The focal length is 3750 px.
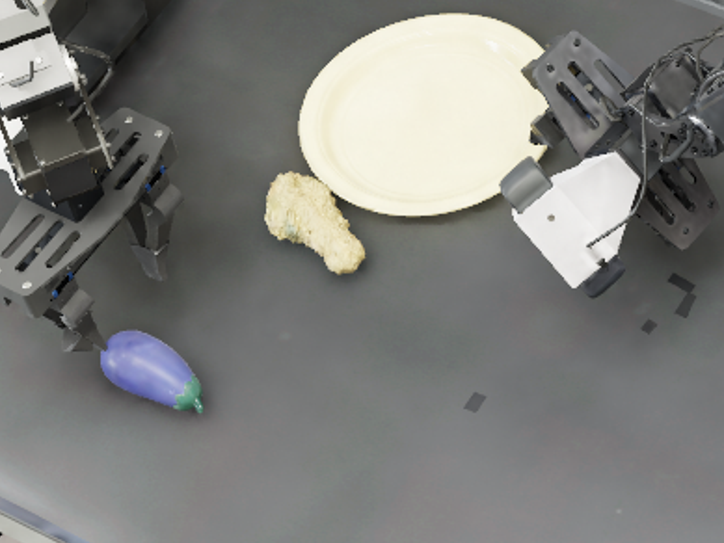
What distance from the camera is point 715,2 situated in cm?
160.7

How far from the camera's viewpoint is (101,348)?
234.0cm

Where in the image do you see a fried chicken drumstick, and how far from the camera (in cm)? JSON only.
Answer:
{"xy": [309, 201], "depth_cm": 245.2}

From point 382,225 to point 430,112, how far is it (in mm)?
100

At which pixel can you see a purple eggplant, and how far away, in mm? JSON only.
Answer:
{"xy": [142, 356], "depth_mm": 2388}

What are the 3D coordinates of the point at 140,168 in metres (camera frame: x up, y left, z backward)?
(0.063, 0.135, -2.287)

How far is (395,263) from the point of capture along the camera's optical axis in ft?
8.03

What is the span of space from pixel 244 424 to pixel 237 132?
251 millimetres

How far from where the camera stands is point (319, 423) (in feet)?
7.79

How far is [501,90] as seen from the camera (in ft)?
8.28

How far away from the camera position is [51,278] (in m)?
2.25

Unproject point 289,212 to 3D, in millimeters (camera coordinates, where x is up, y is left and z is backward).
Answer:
(38, 47, -2453)

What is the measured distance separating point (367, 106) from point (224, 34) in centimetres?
13.3

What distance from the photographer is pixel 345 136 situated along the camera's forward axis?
2.52m

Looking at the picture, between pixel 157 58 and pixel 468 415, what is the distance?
1.322 feet

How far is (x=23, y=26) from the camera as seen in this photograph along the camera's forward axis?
7.142ft
